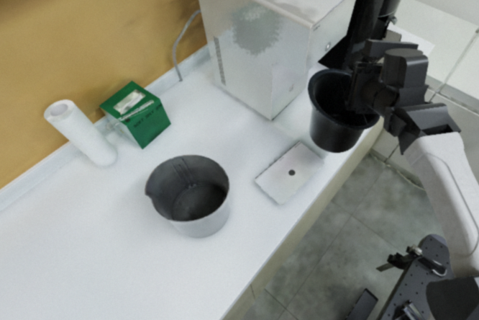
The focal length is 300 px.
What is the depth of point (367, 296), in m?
1.405
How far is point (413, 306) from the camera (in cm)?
70.2
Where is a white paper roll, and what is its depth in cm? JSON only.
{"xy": [62, 115], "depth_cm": 64.1}
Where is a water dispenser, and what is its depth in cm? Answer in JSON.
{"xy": [253, 7], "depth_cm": 62.0}
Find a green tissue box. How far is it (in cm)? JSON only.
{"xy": [146, 112], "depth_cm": 78.7}
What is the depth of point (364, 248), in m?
1.551
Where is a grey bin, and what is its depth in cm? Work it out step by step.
Pixel: (188, 190)
Opposite edges: (162, 162), (224, 224)
Span in the image = √((224 − 162)² + (224 − 162)²) = 88 px
True span ≈ 20.7 cm
Distance = focal length × true span / span in the image = 300 × 20.7 / 88 = 70.6 cm
